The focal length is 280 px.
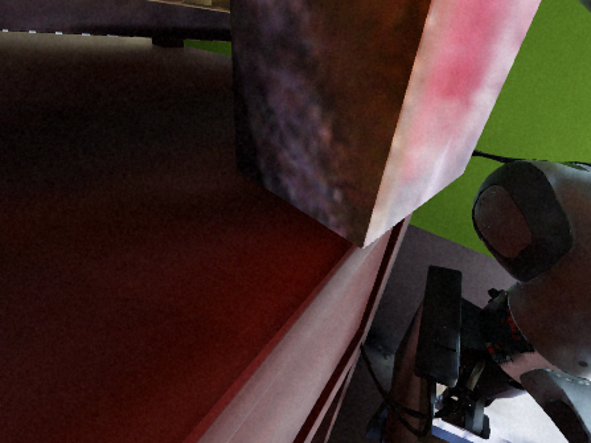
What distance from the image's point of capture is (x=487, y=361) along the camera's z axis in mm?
269

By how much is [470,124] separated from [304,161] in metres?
0.057

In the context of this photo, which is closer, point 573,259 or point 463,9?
point 463,9

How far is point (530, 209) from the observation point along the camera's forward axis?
0.209m

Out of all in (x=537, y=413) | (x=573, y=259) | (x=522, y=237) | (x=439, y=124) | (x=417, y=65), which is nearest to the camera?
(x=417, y=65)

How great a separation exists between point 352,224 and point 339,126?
2.3cm

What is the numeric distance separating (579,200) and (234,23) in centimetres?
25.6

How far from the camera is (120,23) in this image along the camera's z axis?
8.6cm

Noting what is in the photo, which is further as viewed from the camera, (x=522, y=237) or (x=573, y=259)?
(x=522, y=237)

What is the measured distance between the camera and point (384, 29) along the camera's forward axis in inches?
1.84

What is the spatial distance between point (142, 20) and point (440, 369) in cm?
30.0

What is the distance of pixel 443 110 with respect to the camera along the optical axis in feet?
0.210

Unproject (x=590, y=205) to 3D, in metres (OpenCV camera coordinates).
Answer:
(0.211, -0.012, 0.183)

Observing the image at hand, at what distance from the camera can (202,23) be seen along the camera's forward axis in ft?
0.343

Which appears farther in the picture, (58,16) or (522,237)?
(522,237)

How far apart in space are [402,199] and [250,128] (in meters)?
0.048

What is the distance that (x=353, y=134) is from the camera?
0.194 feet

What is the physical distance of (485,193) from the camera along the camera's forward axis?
254 mm

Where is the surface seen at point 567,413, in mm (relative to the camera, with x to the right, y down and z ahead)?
(217, 151, 210)

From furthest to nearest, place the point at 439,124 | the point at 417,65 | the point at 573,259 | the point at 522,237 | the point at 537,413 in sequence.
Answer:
the point at 537,413 → the point at 522,237 → the point at 573,259 → the point at 439,124 → the point at 417,65

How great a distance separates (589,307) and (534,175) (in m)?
0.106

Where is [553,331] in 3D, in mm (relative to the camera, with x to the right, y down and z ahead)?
(201, 84, 204)

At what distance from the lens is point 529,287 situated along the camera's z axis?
0.732ft
